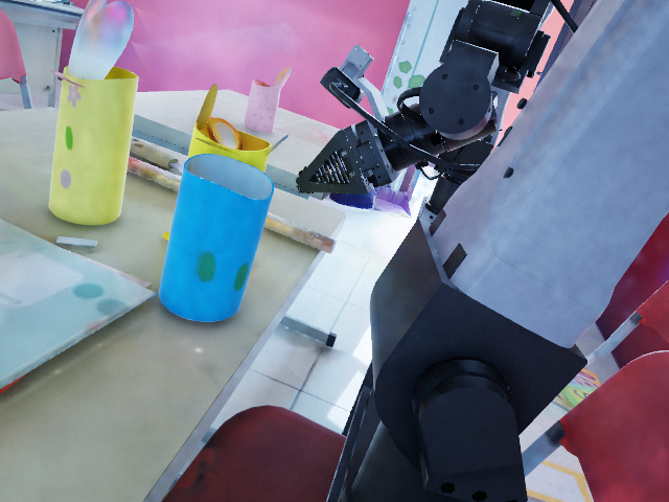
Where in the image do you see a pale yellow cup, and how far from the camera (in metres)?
(77, 175), 0.439 metres

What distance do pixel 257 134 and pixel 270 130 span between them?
0.147 feet

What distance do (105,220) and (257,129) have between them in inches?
24.87

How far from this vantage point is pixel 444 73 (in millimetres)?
392

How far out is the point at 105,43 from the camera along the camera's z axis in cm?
39.9

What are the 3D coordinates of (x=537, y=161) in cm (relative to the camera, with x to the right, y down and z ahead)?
(6.5, -2.9, 15.7)

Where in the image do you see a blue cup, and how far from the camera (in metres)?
(226, 204), 0.339 metres

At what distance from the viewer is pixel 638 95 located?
5.68 inches

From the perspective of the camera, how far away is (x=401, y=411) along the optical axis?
7.26 inches

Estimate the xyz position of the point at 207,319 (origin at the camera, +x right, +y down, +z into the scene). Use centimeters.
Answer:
(-9.8, 5.3, 37.9)

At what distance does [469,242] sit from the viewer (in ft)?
0.549

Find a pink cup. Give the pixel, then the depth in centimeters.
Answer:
(260, 92), 102.8 centimeters

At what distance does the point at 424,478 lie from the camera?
0.189 metres

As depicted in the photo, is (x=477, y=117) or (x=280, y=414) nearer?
(x=477, y=117)

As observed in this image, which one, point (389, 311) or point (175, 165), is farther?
point (175, 165)

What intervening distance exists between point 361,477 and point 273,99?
3.030 ft

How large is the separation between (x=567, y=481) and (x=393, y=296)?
29.92 inches

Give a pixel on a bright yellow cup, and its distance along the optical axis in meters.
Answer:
(255, 155), 0.405 meters

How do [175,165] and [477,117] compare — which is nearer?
[477,117]

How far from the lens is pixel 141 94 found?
3.446 ft

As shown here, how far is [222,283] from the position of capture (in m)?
0.368
